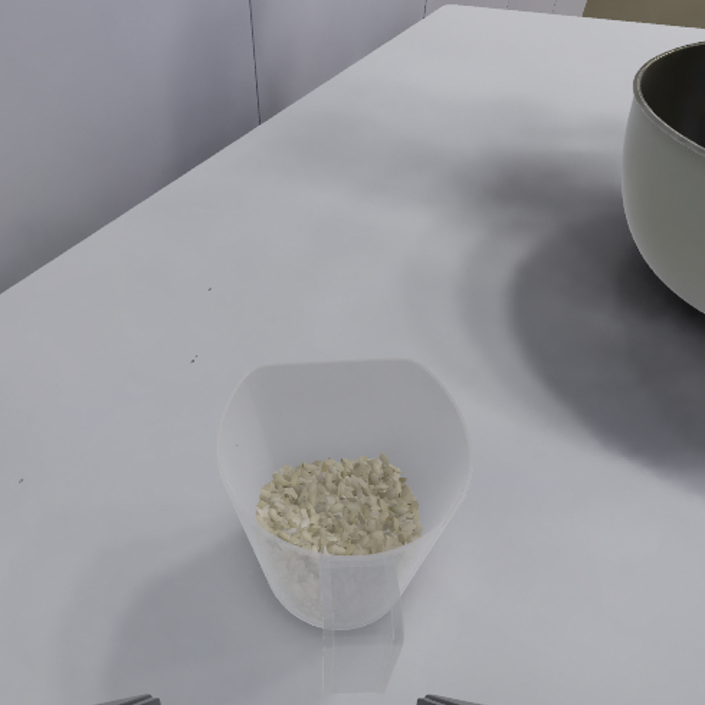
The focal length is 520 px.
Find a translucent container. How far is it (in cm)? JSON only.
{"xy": [323, 462], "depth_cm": 19.4}
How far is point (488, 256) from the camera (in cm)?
32.0
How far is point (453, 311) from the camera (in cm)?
28.8
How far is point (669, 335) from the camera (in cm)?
26.7
